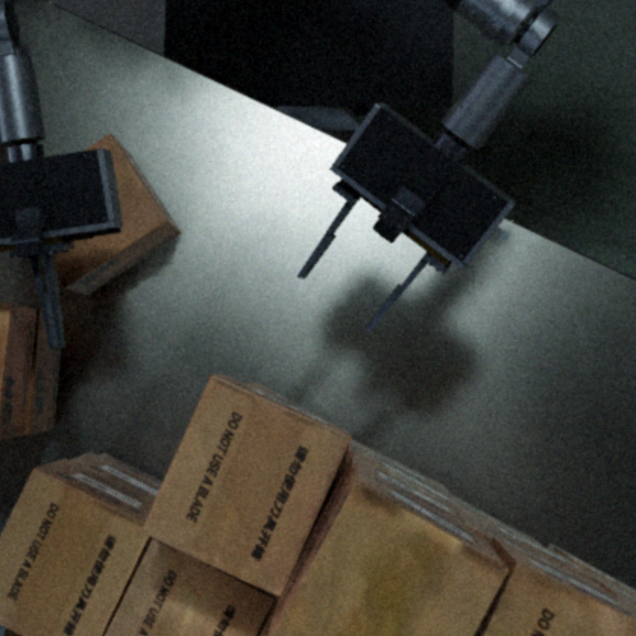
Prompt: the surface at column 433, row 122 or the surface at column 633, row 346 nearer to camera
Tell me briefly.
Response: The surface at column 633, row 346, by the look of it.

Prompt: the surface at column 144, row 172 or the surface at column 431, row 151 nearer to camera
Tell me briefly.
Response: The surface at column 431, row 151, by the look of it.

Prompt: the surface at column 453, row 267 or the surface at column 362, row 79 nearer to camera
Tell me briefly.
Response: The surface at column 453, row 267, by the look of it.

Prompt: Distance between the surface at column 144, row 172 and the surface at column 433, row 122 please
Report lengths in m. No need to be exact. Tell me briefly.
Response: Close to 0.7 m.

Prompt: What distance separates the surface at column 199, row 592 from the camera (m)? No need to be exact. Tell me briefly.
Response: Its depth is about 1.0 m.

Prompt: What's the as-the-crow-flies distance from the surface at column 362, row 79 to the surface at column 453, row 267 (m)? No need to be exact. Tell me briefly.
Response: ~0.6 m

